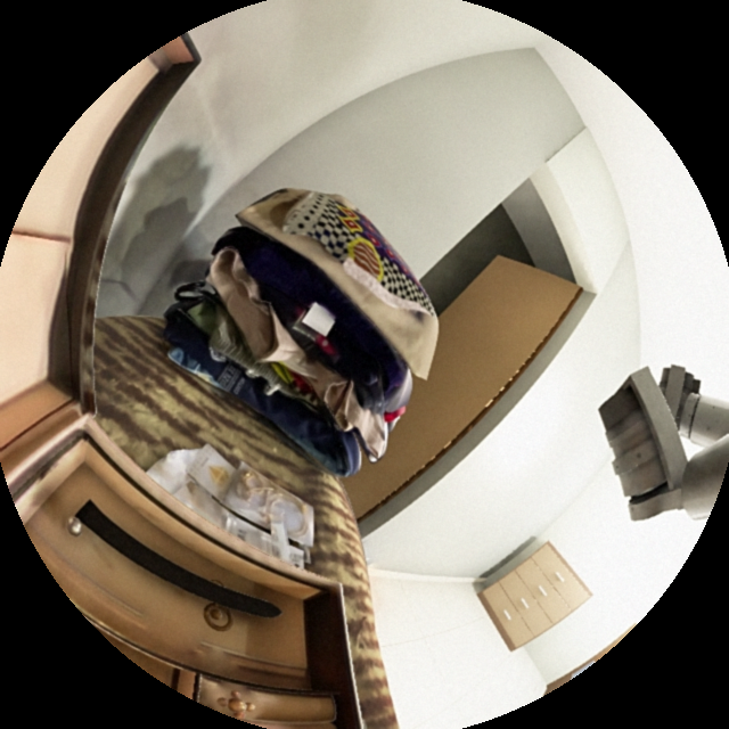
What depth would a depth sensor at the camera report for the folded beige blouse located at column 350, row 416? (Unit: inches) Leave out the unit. 10.8
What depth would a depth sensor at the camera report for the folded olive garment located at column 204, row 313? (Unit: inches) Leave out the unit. 9.5
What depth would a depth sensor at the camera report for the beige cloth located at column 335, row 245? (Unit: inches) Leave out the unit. 9.4
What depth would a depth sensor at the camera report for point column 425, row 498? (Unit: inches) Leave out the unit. 40.3
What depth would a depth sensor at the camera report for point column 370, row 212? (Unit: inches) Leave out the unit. 22.8
